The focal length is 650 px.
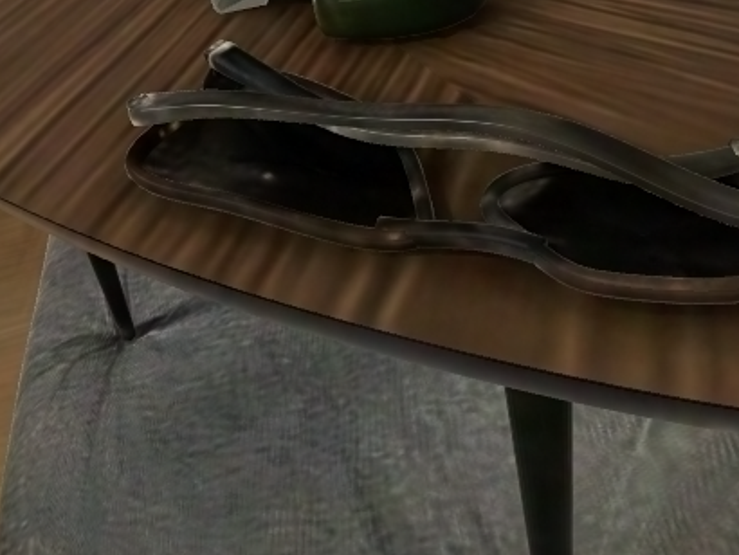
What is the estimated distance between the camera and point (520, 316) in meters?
0.12

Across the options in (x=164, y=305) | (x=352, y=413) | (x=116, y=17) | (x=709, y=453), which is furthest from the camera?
(x=164, y=305)

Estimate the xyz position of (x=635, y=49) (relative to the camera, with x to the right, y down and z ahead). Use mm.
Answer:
(69, -59, 169)

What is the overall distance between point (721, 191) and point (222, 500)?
22.57 inches

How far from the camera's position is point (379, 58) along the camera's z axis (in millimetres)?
182

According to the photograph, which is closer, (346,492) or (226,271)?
(226,271)

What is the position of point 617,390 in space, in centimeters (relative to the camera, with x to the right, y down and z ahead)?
(4.3, 1.9, 10.7)

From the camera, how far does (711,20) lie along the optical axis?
0.567ft

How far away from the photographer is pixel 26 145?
17.7cm

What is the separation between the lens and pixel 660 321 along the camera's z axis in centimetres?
11.4

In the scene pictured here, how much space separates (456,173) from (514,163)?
13mm

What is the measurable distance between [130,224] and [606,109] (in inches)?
4.46

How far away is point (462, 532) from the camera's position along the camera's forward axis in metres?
0.54

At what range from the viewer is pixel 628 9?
0.595ft

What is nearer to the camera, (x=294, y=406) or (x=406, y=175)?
(x=406, y=175)

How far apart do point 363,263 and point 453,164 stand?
3.5 cm

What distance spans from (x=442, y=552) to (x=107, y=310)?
0.50 meters

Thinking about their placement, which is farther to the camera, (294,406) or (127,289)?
(127,289)

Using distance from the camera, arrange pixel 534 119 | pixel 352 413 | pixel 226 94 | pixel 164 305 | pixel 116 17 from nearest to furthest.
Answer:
1. pixel 534 119
2. pixel 226 94
3. pixel 116 17
4. pixel 352 413
5. pixel 164 305

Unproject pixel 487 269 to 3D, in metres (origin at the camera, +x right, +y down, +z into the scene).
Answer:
(0.024, -0.002, 0.128)

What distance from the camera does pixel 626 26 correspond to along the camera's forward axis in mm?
176

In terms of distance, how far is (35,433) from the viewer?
71.5 cm

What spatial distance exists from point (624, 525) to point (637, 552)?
24 mm
